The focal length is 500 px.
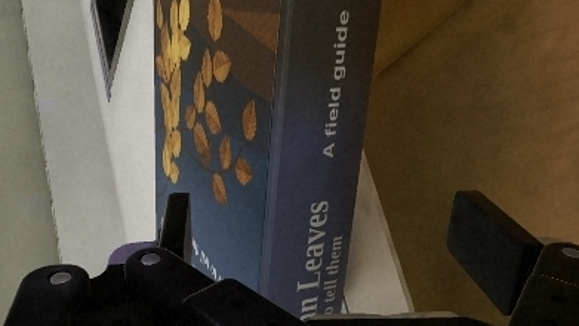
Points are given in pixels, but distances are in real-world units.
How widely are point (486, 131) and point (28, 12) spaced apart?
0.794 m

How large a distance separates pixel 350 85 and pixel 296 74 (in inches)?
0.98

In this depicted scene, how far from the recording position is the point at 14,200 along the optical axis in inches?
29.31

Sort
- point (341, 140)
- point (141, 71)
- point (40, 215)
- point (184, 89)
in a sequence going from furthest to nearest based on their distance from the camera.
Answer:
point (40, 215) > point (141, 71) > point (184, 89) > point (341, 140)

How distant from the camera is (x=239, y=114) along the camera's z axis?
242 mm

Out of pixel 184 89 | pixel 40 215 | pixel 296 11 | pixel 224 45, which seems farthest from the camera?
pixel 40 215

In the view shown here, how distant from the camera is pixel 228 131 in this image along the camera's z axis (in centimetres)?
25.5

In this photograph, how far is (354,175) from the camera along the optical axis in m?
0.233

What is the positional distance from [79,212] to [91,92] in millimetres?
216

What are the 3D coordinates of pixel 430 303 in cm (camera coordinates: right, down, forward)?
(11.7, 11.8, 43.3)

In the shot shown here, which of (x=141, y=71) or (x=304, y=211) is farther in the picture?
(x=141, y=71)

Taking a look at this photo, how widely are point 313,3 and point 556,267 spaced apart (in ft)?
0.404

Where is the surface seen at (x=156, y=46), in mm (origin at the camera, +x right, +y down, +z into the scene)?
(-96, -83, 350)

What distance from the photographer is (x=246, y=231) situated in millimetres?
248

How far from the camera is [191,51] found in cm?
28.9

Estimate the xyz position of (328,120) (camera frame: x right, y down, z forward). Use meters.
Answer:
(0.016, -0.018, 0.213)

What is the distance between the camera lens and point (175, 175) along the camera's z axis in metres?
0.342

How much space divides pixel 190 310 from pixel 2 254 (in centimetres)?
75.6

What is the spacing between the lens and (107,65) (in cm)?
72.8

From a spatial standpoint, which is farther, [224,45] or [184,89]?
[184,89]

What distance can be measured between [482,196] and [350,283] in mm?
121

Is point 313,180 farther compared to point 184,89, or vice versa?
point 184,89

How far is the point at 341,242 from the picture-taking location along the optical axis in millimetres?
242
